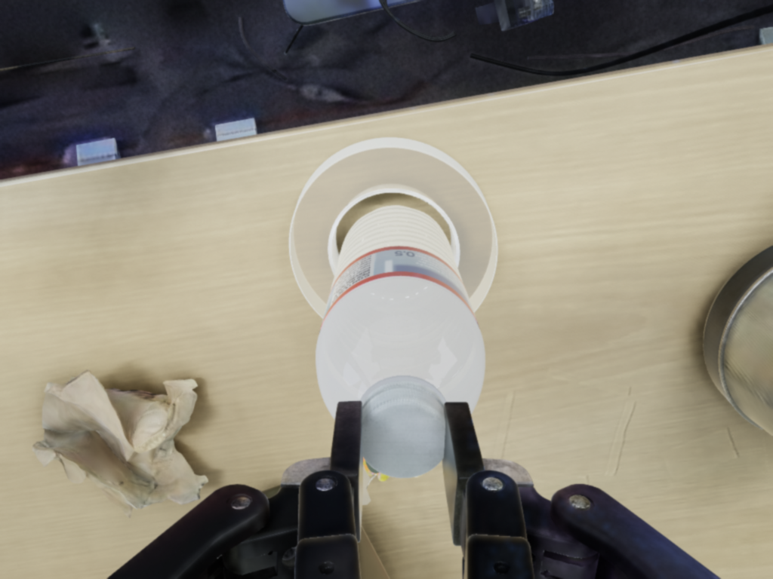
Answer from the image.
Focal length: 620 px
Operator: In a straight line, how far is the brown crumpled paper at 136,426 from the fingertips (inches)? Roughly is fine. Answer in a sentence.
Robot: The distance separating the brown crumpled paper at 136,426 from the fingertips is 11 inches.
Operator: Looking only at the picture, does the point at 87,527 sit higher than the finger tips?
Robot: No.
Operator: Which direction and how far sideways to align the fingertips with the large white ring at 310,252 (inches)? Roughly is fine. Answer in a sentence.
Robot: The lateral move that lines the hand up with the large white ring at 310,252 is 2 inches to the left.
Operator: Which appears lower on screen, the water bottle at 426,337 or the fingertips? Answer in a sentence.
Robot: The fingertips are lower in the photo.
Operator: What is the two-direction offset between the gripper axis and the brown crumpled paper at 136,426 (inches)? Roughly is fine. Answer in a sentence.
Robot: The in-plane displacement from the gripper axis to the brown crumpled paper at 136,426 amounts to 7 inches to the left and 5 inches down.
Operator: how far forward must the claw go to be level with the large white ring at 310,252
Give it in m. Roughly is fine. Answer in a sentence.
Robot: Only counting the approach direction, the large white ring at 310,252 is forward of the fingertip plane by 0.20 meters.
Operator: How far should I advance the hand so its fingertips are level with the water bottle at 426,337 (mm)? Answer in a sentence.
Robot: Along where the gripper points, the separation between its tips and the water bottle at 426,337 is 21 millimeters.
